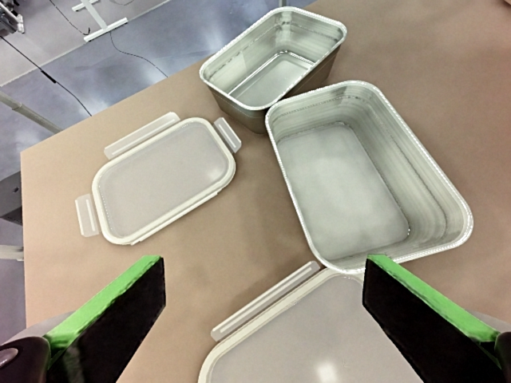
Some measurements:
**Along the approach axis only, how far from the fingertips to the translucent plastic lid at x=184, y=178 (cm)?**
16 cm.

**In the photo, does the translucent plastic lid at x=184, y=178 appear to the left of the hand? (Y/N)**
Y.

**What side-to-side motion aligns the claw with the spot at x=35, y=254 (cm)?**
30 cm left.

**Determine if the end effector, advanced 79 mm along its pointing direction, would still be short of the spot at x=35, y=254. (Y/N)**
Y.

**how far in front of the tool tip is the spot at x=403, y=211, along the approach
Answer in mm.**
108 mm.

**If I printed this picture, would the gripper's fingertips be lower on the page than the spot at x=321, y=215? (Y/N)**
Y.

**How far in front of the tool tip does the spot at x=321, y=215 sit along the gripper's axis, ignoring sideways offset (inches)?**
5 in.

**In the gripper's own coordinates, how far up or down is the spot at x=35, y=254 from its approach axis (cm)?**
7 cm down.

